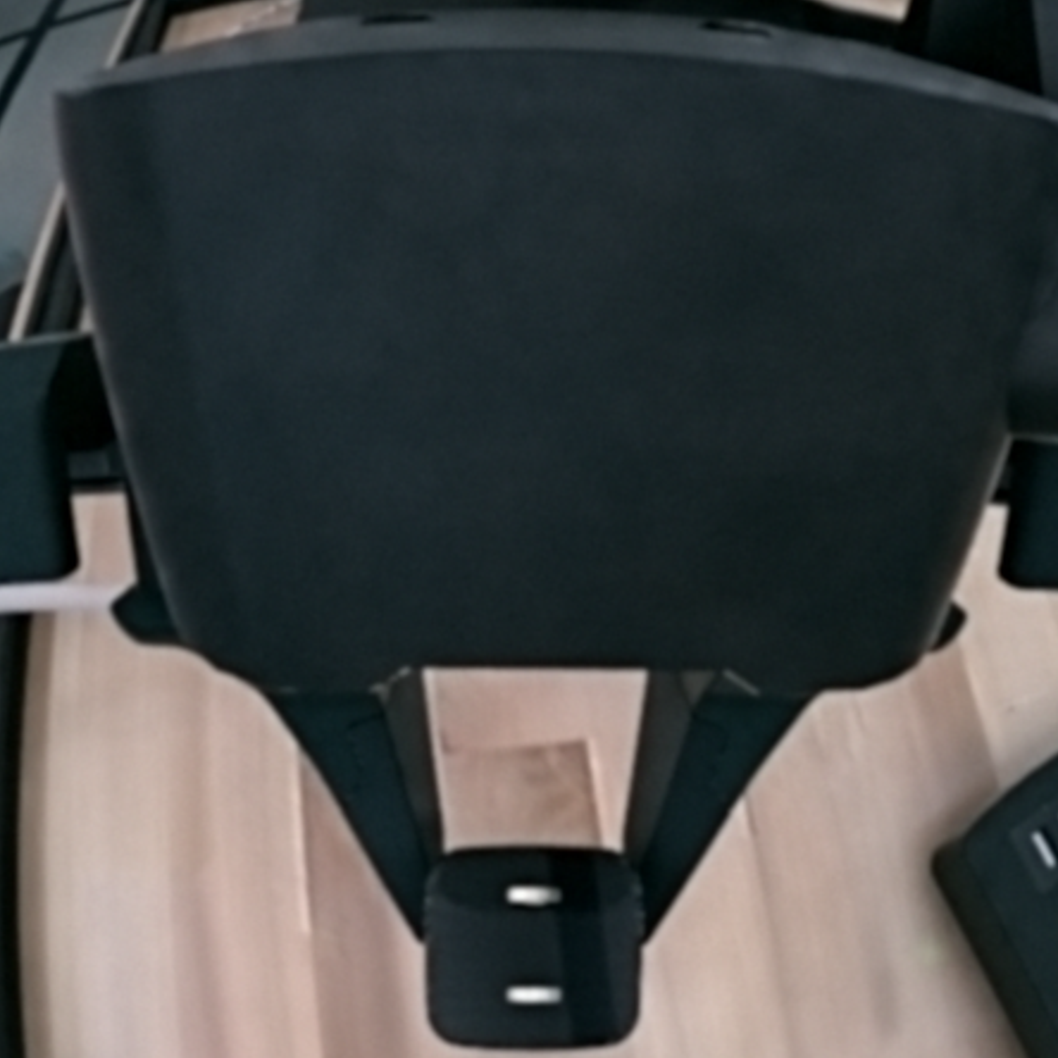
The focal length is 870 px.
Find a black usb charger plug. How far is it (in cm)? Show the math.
Pixel: (527, 913)
Edges: (424, 948), (642, 948)
Size in the image = 642 - 424 = 218 px
True size ~ 3.1 cm
Distance = focal length * true size / size in the image = 870 * 3.1 / 218 = 12.4 cm
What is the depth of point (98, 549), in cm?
30.1
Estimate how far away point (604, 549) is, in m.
0.038
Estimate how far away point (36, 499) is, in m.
0.086
